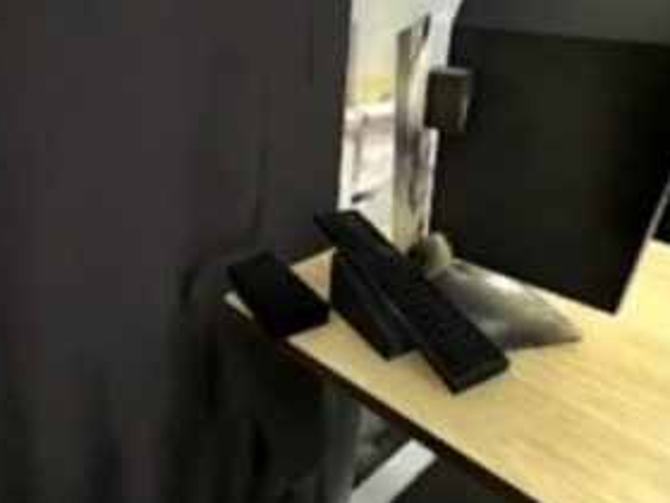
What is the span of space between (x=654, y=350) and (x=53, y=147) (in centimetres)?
78.5

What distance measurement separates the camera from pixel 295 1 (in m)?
0.763

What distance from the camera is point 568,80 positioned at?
22.80 inches

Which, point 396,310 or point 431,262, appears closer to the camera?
point 396,310

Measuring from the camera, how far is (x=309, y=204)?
0.927 metres

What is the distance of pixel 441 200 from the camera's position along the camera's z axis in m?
0.803

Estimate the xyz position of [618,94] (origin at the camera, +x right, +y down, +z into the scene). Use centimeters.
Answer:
(27.7, -14.7, 53.6)

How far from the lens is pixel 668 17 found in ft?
1.631

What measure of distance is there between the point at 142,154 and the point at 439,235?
0.435 m

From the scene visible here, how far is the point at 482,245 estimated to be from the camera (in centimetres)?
75.1

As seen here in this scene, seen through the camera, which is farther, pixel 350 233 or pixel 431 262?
pixel 431 262

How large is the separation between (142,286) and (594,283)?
589 millimetres

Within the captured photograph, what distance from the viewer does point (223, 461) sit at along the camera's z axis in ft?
3.251

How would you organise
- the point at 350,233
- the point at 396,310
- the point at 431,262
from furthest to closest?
1. the point at 431,262
2. the point at 350,233
3. the point at 396,310

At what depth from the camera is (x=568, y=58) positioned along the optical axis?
1.886 feet

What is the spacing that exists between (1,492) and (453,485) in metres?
1.153

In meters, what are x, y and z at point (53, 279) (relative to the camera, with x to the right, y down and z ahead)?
(-0.352, 0.041, 0.612)
